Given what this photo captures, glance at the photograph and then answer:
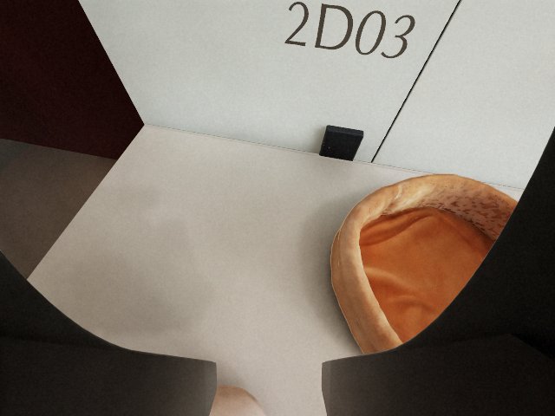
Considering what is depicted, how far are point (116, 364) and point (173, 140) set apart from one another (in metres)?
0.377

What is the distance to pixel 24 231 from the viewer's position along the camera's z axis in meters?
1.080

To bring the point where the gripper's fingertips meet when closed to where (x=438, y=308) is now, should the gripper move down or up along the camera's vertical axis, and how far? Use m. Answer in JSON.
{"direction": "down", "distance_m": 0.039}

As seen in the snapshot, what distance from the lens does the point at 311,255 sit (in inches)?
10.84

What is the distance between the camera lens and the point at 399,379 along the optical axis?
38mm

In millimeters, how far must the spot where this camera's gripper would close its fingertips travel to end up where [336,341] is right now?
163

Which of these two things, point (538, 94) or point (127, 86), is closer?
point (538, 94)

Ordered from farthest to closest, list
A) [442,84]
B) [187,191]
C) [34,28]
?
[34,28], [187,191], [442,84]

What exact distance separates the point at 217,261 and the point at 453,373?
0.852 feet

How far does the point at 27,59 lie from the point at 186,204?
1.150 meters

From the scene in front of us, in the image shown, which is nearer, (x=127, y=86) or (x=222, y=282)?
(x=222, y=282)

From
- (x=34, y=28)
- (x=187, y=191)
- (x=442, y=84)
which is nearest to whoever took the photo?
(x=442, y=84)

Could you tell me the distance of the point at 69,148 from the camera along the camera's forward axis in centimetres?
132.4

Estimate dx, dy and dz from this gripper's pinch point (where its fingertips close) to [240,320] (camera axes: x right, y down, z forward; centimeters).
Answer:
(-3.4, 4.7, 14.3)

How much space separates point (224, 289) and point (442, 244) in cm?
26.2

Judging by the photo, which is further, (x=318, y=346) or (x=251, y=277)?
(x=251, y=277)

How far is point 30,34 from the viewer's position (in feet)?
2.613

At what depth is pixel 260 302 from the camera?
0.808ft

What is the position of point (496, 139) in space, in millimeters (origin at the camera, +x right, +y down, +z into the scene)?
(274, -85, 293)

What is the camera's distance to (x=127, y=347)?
22.1 cm

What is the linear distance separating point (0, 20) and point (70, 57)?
0.672 feet

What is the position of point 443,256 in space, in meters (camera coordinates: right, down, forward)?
(0.196, 0.058, 0.276)

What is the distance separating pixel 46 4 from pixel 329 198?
1.051 m

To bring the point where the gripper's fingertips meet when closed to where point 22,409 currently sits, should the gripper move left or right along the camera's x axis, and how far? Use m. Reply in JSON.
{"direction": "left", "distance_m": 0.024}

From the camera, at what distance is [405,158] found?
344mm

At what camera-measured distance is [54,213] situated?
113.5 cm

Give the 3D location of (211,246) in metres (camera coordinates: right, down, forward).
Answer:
(-0.078, 0.046, 0.276)
